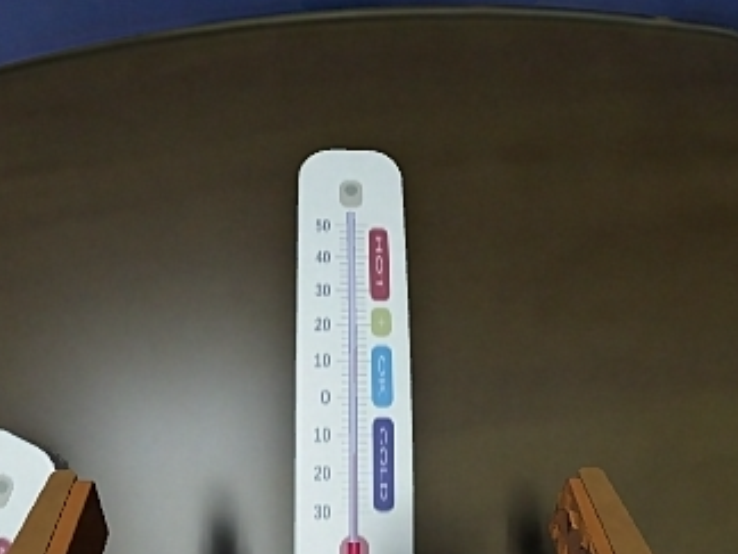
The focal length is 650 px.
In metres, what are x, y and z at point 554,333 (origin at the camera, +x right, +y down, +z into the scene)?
(0.056, 0.016, 0.189)

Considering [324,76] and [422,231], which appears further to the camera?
[324,76]

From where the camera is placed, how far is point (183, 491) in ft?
0.53

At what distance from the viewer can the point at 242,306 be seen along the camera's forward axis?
0.602ft

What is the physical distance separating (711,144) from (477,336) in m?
0.13

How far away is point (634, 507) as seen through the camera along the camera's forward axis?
17.1 centimetres

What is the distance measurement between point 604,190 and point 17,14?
21.5 cm

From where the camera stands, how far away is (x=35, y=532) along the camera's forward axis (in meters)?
0.08

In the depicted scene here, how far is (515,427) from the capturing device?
0.18 meters

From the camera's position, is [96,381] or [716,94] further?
[716,94]

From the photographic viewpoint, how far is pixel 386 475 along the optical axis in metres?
0.16

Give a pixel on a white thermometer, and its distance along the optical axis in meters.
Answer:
(363, 413), 0.166 meters

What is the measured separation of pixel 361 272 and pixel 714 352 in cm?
11.8

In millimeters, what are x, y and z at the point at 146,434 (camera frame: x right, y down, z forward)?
(-61, 42, 167)

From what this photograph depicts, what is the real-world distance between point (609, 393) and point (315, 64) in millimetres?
145

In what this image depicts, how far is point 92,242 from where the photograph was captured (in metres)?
0.19

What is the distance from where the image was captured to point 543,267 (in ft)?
0.65
